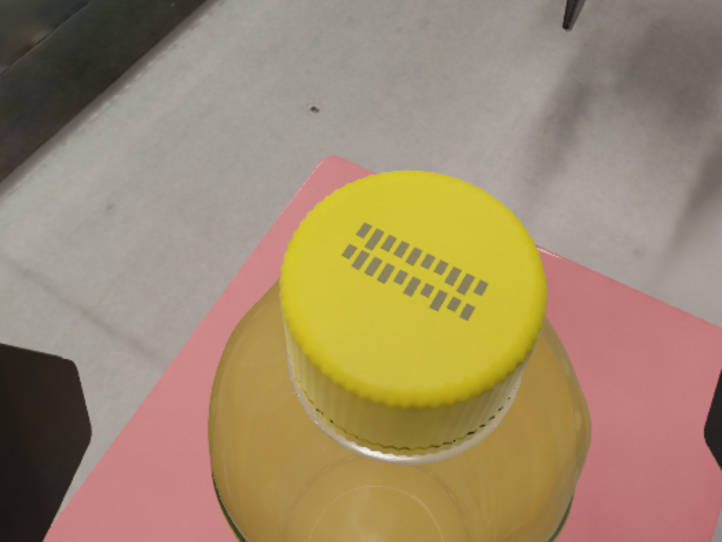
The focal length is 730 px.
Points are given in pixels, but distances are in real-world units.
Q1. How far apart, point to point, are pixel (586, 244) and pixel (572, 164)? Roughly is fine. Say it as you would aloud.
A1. six centimetres

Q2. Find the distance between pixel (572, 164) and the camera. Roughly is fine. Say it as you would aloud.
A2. forty-nine centimetres

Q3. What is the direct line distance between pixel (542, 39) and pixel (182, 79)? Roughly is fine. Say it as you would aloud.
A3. twenty-seven centimetres

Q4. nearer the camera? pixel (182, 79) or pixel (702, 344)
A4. pixel (702, 344)

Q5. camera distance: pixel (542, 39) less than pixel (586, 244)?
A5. no

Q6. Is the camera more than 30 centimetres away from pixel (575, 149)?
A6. yes

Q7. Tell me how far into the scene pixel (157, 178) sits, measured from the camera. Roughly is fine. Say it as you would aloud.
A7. forty-nine centimetres

